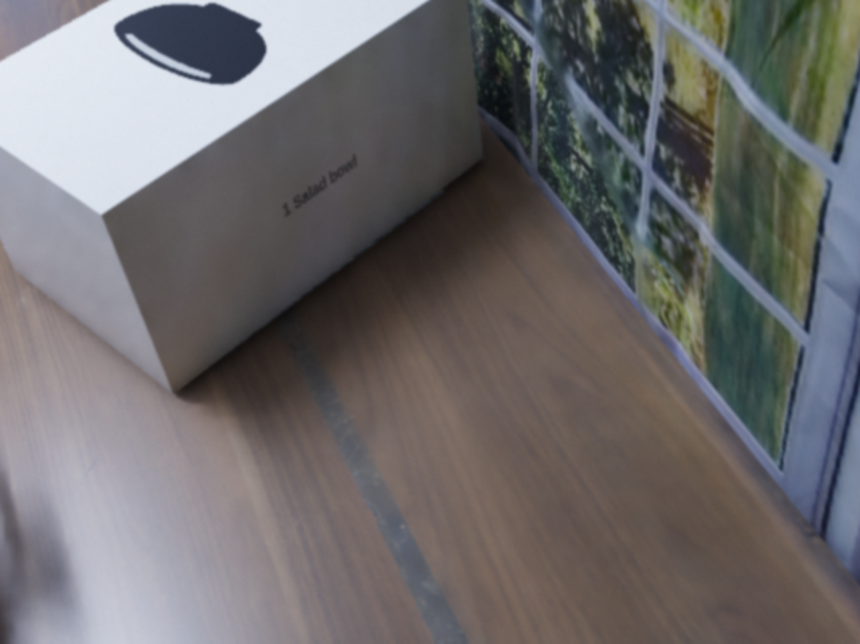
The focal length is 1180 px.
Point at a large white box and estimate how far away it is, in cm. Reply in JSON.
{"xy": [112, 200], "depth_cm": 85.9}
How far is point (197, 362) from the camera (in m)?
0.991
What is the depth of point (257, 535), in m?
0.873
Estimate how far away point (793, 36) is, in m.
0.648
